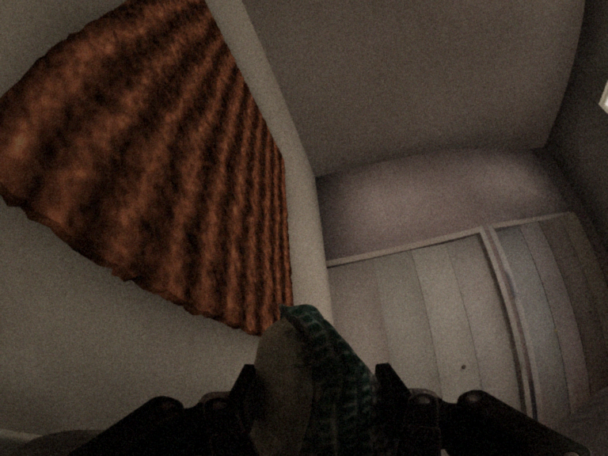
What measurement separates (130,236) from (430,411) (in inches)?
17.78

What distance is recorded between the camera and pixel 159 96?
49.3cm

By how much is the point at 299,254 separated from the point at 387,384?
1.497 metres

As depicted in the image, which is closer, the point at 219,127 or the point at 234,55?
the point at 219,127

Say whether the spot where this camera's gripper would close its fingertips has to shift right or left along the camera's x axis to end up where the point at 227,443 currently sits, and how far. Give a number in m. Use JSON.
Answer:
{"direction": "left", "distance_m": 0.027}

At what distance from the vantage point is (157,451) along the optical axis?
60 mm

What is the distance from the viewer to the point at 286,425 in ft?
0.285

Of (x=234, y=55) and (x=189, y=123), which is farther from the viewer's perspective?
(x=234, y=55)

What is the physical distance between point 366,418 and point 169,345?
1.518 feet

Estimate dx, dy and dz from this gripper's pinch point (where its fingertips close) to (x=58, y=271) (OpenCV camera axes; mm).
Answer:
(-334, -21, 118)

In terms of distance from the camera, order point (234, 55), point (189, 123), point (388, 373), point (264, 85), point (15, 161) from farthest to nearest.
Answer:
point (264, 85) > point (234, 55) > point (189, 123) > point (15, 161) > point (388, 373)

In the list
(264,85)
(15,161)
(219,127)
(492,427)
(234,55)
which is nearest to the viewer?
(492,427)

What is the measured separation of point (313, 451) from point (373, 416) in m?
0.029

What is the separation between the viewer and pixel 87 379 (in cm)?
23.4

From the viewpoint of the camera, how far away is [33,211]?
0.205 meters

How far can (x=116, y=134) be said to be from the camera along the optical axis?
363 mm

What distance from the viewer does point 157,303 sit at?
42.6cm

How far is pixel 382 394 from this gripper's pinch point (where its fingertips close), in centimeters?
3.8

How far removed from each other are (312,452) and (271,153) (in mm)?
1371

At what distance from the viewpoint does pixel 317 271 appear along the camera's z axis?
205.5cm

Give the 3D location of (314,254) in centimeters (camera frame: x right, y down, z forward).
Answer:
(8.4, 20.8, 207.3)

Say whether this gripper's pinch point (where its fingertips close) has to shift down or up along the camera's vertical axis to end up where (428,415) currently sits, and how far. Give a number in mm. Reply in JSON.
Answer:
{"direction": "up", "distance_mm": 17}

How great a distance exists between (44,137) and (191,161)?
0.393 m

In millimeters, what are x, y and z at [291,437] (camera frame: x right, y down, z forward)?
(-5, 82, 82)

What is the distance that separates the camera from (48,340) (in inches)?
7.83

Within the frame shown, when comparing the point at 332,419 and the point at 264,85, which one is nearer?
the point at 332,419

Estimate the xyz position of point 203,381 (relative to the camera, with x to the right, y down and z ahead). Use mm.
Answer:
(-218, 333, 479)
